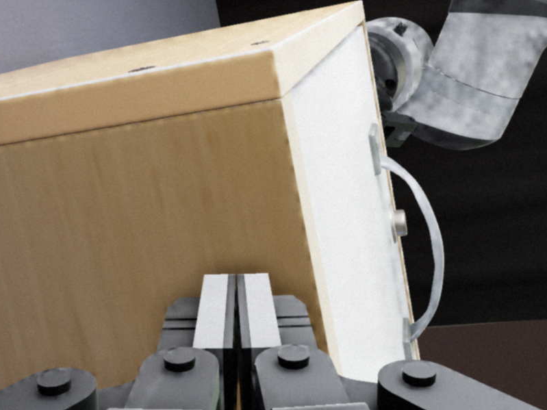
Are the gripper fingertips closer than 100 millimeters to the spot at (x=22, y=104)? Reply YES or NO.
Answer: YES
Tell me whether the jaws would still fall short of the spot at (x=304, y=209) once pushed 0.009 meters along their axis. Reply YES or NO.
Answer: YES
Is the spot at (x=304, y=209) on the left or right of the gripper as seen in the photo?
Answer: Right
